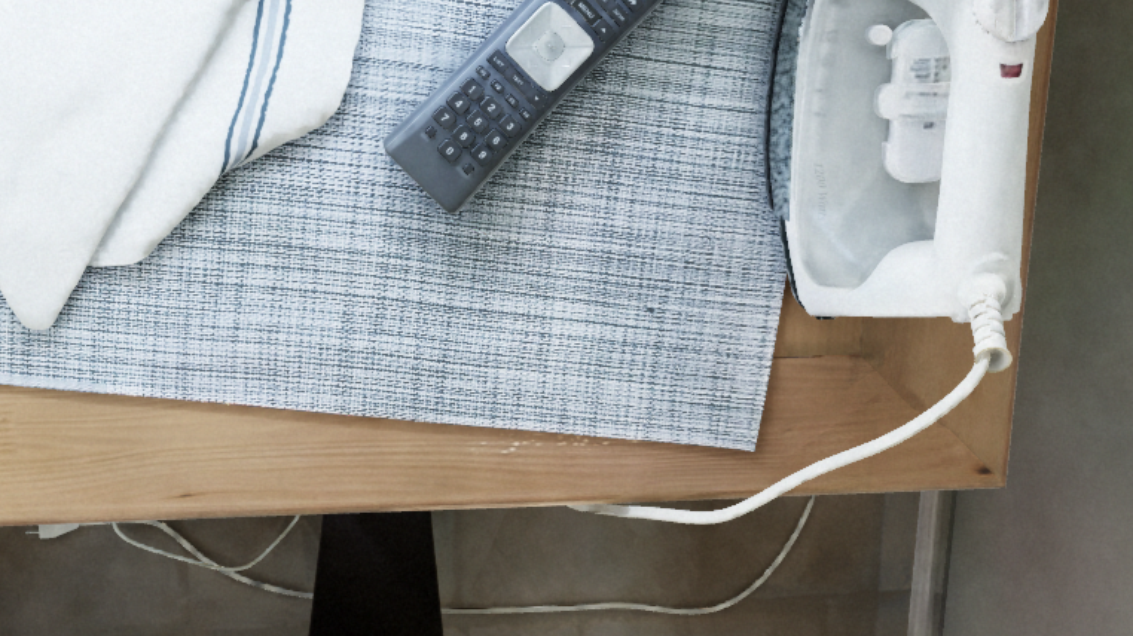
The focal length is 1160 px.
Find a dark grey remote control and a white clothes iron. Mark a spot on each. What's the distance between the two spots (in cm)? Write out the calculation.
Dark grey remote control: at (531, 73), depth ~ 56.7 cm
White clothes iron: at (861, 6), depth ~ 55.2 cm
Offset in the image plane ~ 15.8 cm
Depth offset = 56.7 - 55.2 = 1.5 cm
Straight-line distance = sqrt(offset in the image plane**2 + depth offset**2) = sqrt(15.8**2 + 1.5**2) = 15.9 cm
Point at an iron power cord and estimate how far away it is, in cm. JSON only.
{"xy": [827, 462], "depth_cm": 51.8}
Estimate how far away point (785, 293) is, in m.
0.631
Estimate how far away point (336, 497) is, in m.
0.639
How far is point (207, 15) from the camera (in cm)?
56.9
